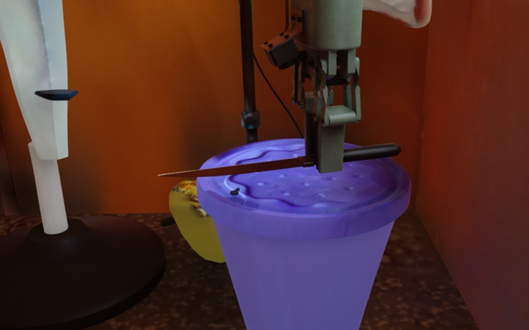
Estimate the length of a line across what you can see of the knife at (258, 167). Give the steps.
True size ~ 12.1 cm
Opposite edges: (187, 177), (316, 159)
Apparent size = sqrt((316 - 187)**2 + (177 - 159)**2) = 130 px
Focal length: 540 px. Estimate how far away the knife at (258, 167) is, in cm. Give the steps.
Depth = focal length * true size / apparent size = 540 * 12.1 / 130 = 50.3 cm
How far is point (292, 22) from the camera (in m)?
0.493
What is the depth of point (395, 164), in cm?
61.1
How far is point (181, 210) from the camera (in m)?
0.784
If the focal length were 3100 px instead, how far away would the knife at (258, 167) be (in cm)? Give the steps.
Depth = focal length * true size / apparent size = 3100 * 12.1 / 130 = 288.5 cm
